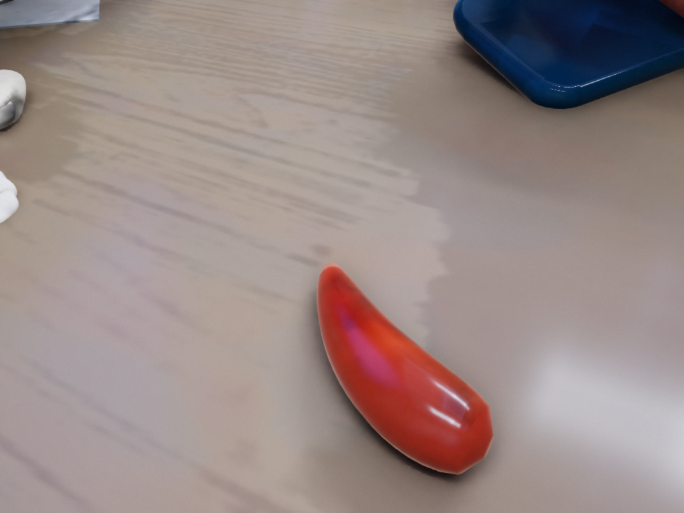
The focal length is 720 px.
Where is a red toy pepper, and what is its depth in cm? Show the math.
Position in the image: (425, 409)
Edge pixels: (359, 411), (419, 345)
Size in pixels = √((419 - 359)² + (411 - 345)²) = 89 px
Actual size ≈ 2.4 cm
Depth = focal length · actual size / size in pixels = 720 · 2.4 / 89 = 19.4 cm
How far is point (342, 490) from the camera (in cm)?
19.2
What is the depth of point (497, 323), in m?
0.24
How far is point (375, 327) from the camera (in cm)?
20.5
